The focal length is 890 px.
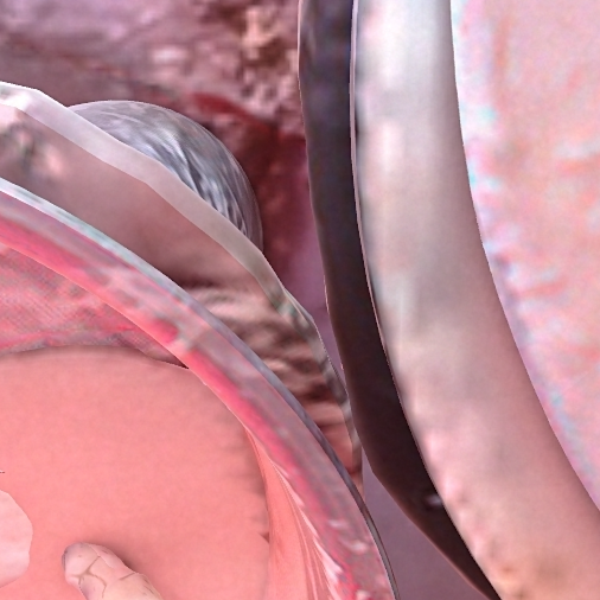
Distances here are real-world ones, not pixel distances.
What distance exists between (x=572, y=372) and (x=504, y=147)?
4.3 cm

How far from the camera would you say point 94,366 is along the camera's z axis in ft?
1.517

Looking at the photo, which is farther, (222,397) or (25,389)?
(25,389)

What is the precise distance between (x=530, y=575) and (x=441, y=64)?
106 millimetres

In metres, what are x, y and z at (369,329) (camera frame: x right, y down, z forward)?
(0.015, 0.006, 0.190)

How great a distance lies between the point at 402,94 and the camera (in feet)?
0.491

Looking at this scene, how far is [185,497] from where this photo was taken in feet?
1.586

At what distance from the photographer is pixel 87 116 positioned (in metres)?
0.780

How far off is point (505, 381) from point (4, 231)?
17.9 centimetres

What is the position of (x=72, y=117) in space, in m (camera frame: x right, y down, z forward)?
(-0.113, -0.091, 0.447)

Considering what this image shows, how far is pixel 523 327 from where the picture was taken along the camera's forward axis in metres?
0.156

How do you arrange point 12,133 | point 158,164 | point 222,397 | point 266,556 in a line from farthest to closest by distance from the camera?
point 266,556
point 158,164
point 12,133
point 222,397

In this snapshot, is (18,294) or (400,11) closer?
(400,11)

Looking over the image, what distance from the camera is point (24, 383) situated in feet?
1.518

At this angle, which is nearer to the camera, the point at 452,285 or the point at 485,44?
the point at 485,44

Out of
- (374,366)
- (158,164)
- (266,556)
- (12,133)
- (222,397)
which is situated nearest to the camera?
(374,366)

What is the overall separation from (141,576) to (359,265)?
1.106 feet

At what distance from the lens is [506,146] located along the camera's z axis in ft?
0.475

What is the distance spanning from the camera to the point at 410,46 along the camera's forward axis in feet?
0.482

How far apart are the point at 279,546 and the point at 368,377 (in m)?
0.297

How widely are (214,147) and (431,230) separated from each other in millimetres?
775

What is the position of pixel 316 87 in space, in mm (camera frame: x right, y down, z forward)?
(3, -42, 174)

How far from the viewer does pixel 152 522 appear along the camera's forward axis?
19.20 inches
